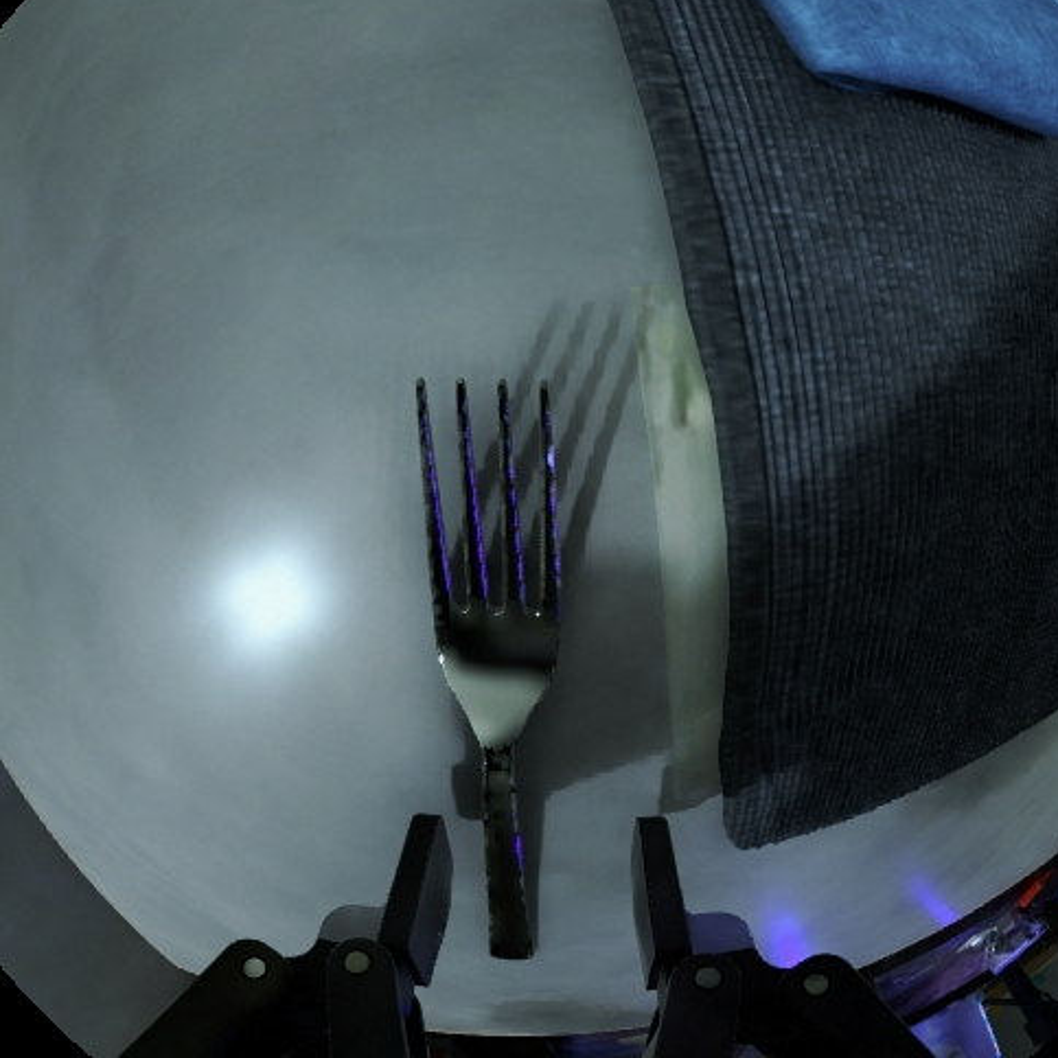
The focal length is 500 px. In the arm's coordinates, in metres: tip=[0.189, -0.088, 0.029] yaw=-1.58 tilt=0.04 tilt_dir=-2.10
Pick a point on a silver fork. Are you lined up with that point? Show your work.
Silver fork: pixel (496, 645)
Spot straight below the gripper: (539, 810)
Error right in the picture ≈ -0.007 m
Error up in the picture ≈ 0.053 m
Picture right, in the arm's axes = (cos(yaw), sin(yaw)) = (cos(-1.58), sin(-1.58)) = (-0.009, -1.000)
Picture up, in the arm's axes = (-sin(yaw), cos(yaw)) = (1.000, -0.009)
Move = error right * picture right + error up * picture up = -0.007 * (-0.009, -1.000) + 0.053 * (1.000, -0.009) = (0.053, 0.007) m
New position = tip + move = (0.189, -0.088) + (0.053, 0.007) = (0.242, -0.081) m
Length of the move = sqrt(0.053^2 + 0.007^2) = 0.053 m
Lined up (within 0.02 m)? 0.053 >= 0.02, so no
